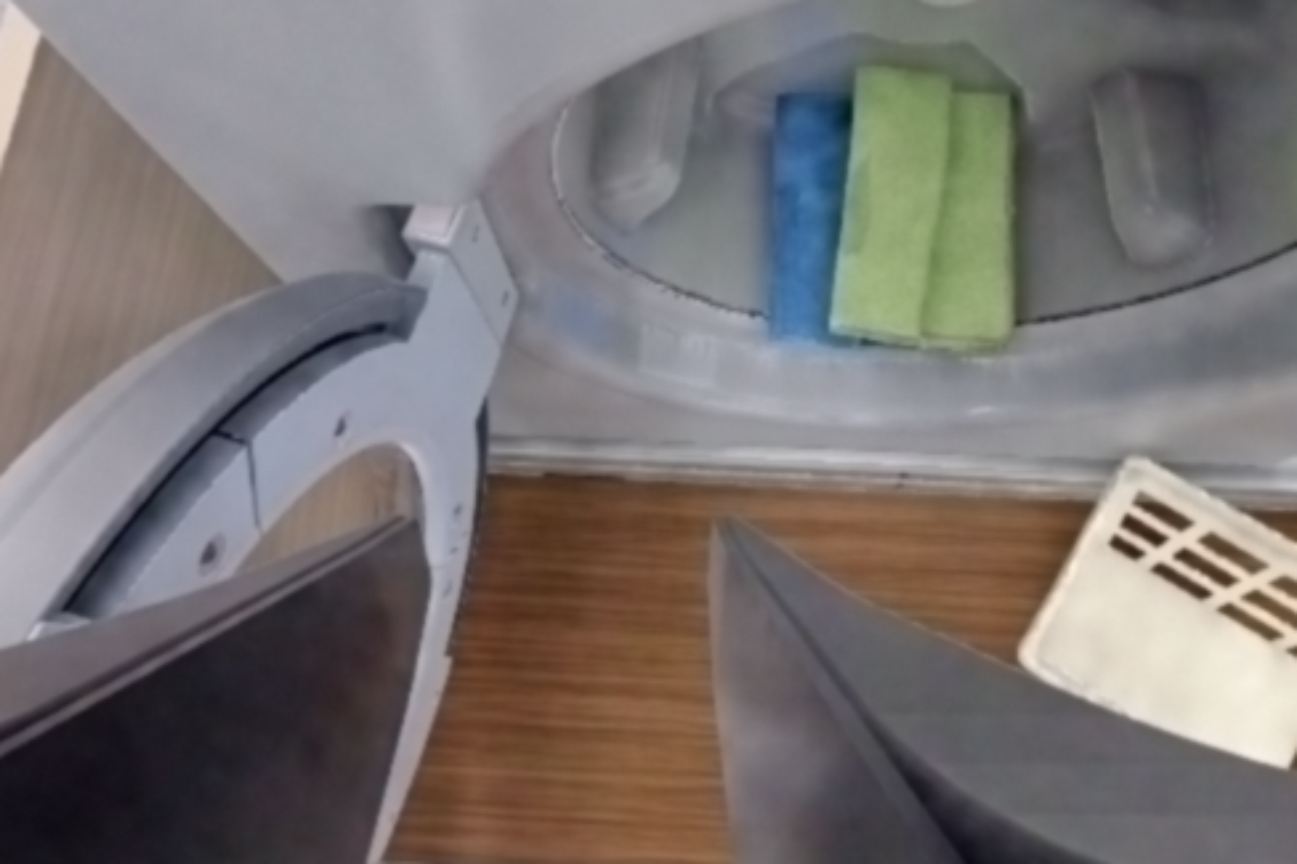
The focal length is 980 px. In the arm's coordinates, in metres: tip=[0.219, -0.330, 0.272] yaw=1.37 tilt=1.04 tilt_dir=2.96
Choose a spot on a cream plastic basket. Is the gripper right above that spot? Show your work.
Cream plastic basket: pixel (1237, 692)
Spot straight below the gripper: (650, 651)
Offset right in the image ≈ 0.256 m
Offset up in the image ≈ -0.018 m
Image right, in the arm's axes = (cos(yaw), sin(yaw)) = (cos(1.37), sin(1.37)) = (0.199, 0.980)
Image up, in the arm's axes = (-sin(yaw), cos(yaw)) = (-0.980, 0.199)
Move = offset right * image right + offset up * image up = 0.256 * (0.199, 0.980) + (-0.018) * (-0.980, 0.199) = (0.069, 0.247) m
New position = tip + move = (0.219, -0.330) + (0.069, 0.247) = (0.288, -0.083) m
Length of the move = sqrt(0.069^2 + 0.247^2) = 0.256 m
Lined up (within 0.02 m)? 0.256 >= 0.02, so no
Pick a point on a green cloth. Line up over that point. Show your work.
Green cloth: pixel (936, 275)
Spot straight below the gripper: (650, 651)
Offset right in the image ≈ 0.110 m
Offset up in the image ≈ 0.128 m
Image right, in the arm's axes = (cos(yaw), sin(yaw)) = (cos(1.37), sin(1.37)) = (0.199, 0.980)
Image up, in the arm's axes = (-sin(yaw), cos(yaw)) = (-0.980, 0.199)
Move = offset right * image right + offset up * image up = 0.110 * (0.199, 0.980) + 0.128 * (-0.980, 0.199) = (-0.104, 0.133) m
New position = tip + move = (0.219, -0.330) + (-0.104, 0.133) = (0.115, -0.197) m
Length of the move = sqrt((-0.104)^2 + 0.133^2) = 0.169 m
Lined up already (within 0.02 m)? 0.169 >= 0.02, so no
